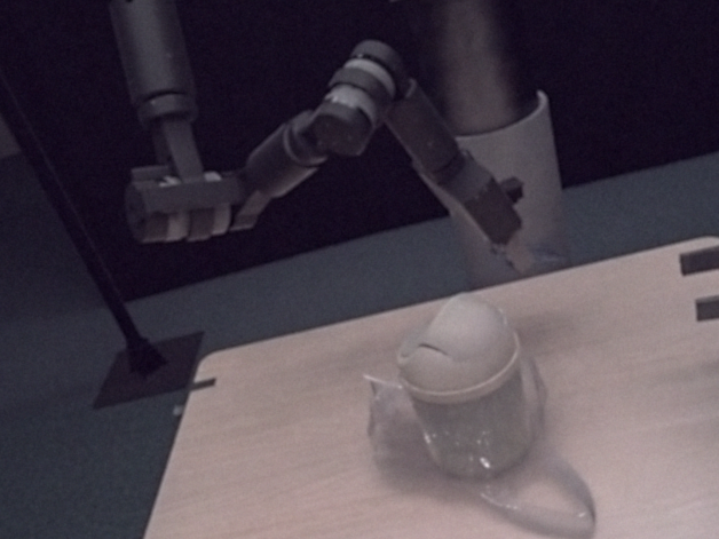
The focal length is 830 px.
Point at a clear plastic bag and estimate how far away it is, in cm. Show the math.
Pixel: (407, 436)
Opposite edges: (381, 473), (550, 444)
Size in pixels = sqrt((550 - 381)**2 + (473 - 444)**2) = 171 px
Actual size ~ 19.1 cm
Distance = focal length * actual size / size in pixels = 830 * 19.1 / 171 = 92.7 cm
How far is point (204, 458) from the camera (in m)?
1.124
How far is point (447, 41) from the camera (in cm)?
114.2
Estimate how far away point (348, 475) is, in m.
1.011
